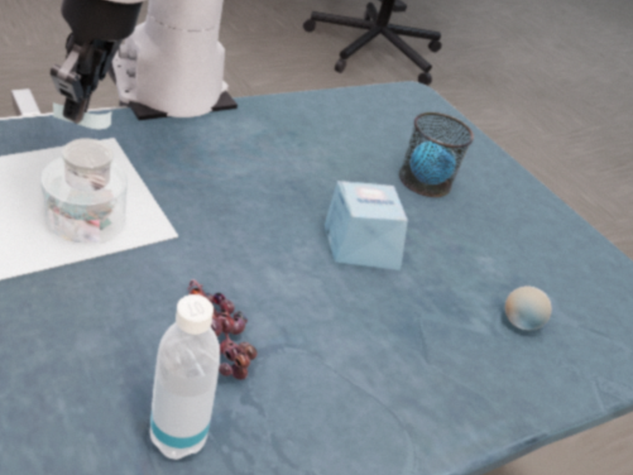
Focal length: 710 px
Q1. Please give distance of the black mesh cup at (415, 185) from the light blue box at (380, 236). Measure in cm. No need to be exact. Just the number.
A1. 22

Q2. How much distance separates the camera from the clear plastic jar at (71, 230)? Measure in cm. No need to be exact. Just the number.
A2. 83

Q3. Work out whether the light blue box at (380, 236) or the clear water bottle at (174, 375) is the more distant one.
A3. light blue box

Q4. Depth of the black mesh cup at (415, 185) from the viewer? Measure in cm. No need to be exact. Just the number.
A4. 110

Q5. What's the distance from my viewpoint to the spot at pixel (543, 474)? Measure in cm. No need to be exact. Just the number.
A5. 168

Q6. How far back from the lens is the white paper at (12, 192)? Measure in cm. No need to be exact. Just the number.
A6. 88

